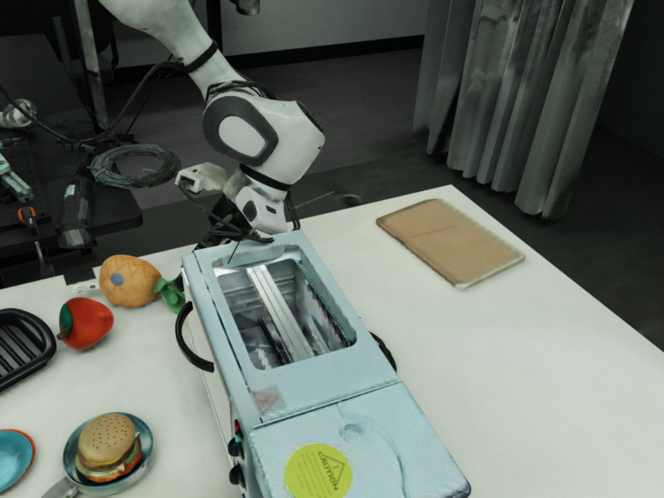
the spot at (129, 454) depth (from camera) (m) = 0.737
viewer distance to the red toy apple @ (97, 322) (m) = 0.881
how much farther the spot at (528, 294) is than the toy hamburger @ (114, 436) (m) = 0.377
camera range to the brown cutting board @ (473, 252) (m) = 1.172
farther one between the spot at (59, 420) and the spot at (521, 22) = spot at (521, 22)
